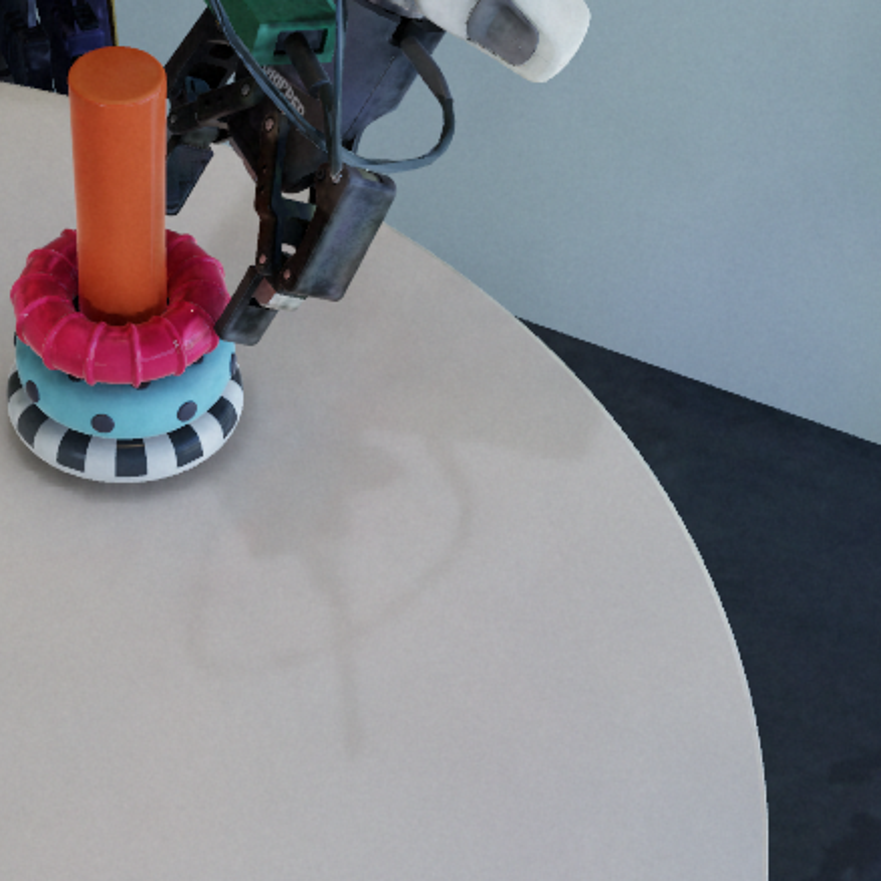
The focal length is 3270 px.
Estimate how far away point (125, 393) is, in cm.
141.1
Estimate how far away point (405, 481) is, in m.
1.46
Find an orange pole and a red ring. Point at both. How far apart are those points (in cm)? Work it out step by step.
Orange pole: pixel (107, 137), depth ≈ 134.2 cm
Red ring: pixel (111, 365), depth ≈ 139.4 cm
Difference in the image plane ≈ 9.1 cm
Depth difference = 139.4 - 134.2 = 5.2 cm
Total distance = √(difference in the image plane² + depth difference²) = √(9.1² + 5.2²) = 10.5 cm
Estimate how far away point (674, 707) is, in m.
1.37
